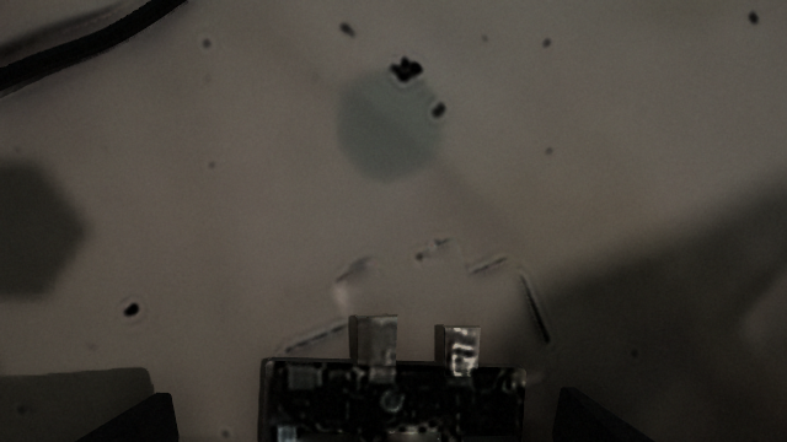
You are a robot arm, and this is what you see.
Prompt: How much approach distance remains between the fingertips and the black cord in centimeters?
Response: 4.3

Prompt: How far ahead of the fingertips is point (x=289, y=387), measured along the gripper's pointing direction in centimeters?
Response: 1.3

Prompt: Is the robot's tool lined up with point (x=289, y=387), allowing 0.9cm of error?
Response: No

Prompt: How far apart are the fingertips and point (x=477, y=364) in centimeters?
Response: 3.0

